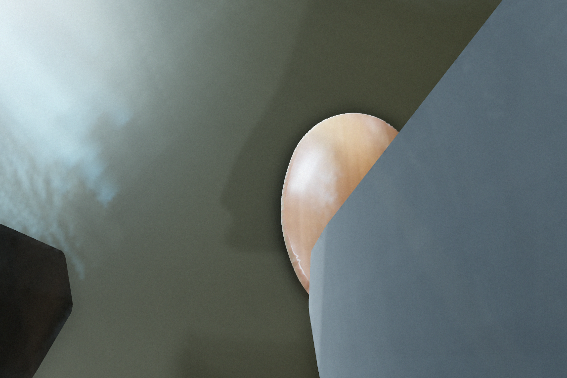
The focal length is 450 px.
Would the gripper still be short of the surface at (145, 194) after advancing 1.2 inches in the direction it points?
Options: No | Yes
Yes
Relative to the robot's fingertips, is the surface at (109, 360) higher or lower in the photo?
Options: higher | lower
lower
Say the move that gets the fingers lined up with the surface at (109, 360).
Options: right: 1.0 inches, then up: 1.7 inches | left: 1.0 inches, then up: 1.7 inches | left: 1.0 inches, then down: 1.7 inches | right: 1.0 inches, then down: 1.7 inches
left: 1.0 inches, then down: 1.7 inches
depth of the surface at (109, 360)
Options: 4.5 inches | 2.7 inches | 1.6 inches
4.5 inches
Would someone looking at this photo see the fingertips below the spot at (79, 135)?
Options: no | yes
yes
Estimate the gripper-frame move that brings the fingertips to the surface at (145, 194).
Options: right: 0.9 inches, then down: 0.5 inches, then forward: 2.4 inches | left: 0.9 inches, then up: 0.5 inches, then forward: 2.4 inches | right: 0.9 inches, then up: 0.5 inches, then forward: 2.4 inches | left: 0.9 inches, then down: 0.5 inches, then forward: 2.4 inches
left: 0.9 inches, then down: 0.5 inches, then forward: 2.4 inches
